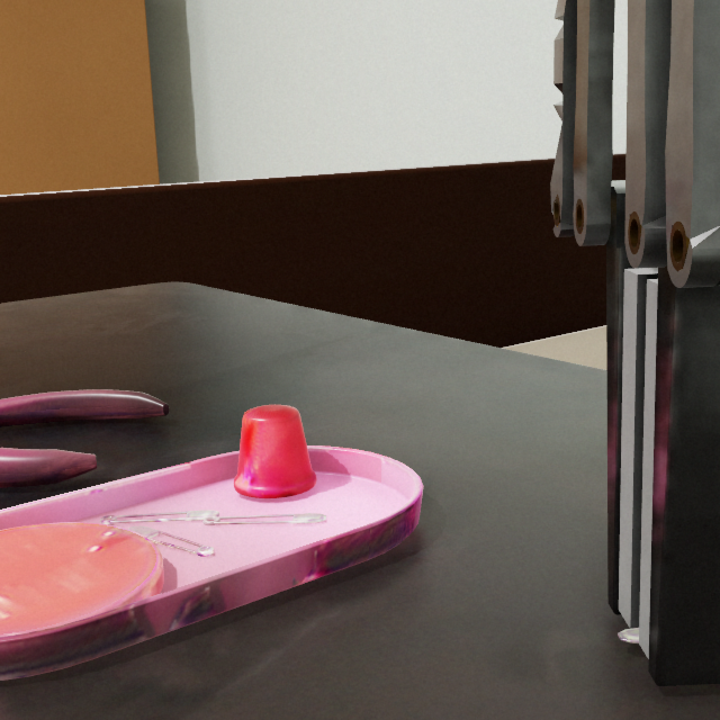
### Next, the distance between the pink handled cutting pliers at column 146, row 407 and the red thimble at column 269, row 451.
8.9 centimeters.

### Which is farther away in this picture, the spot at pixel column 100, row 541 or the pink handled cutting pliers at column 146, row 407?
The pink handled cutting pliers at column 146, row 407.

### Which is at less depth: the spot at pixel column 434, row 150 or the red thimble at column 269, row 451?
The red thimble at column 269, row 451.

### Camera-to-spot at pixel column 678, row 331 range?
14.2 centimeters.

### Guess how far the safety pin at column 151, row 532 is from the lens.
22.6 centimeters.

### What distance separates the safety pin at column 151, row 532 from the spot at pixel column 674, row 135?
14.8 centimeters.

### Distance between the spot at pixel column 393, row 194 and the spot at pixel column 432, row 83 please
74.4 centimeters.

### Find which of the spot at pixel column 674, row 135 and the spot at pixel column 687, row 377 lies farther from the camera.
The spot at pixel column 687, row 377.

